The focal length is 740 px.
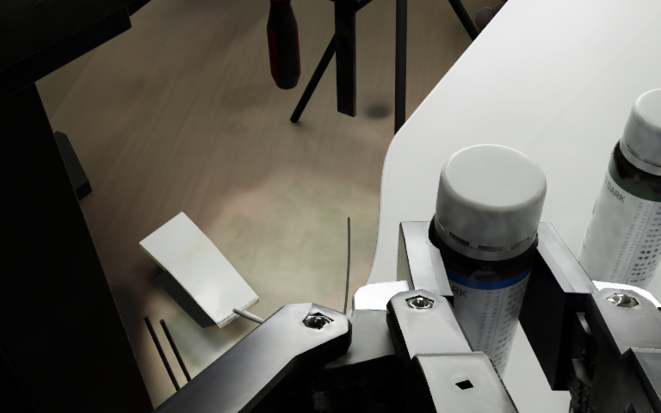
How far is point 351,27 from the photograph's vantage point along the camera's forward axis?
55.6 cm

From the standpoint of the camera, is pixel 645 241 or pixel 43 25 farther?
pixel 43 25

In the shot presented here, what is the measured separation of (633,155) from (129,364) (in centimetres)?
55.1

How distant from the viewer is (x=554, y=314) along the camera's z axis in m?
0.14

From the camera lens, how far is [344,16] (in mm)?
553

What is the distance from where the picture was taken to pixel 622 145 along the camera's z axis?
202 millimetres

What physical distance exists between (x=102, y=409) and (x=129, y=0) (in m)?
0.40

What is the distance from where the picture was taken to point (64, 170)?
0.50 m

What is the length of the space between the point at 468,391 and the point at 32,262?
0.47m

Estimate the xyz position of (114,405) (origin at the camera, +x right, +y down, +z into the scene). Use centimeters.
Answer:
(-19.6, 18.1, 66.8)

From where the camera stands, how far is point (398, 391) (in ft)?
0.42

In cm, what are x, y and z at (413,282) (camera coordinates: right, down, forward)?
(1.6, 1.5, 14.2)

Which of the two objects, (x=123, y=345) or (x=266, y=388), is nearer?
(x=266, y=388)

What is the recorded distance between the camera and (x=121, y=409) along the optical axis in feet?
2.23

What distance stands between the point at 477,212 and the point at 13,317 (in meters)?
0.46

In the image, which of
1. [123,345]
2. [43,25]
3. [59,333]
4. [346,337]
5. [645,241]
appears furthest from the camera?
[123,345]

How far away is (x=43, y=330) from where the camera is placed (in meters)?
0.55
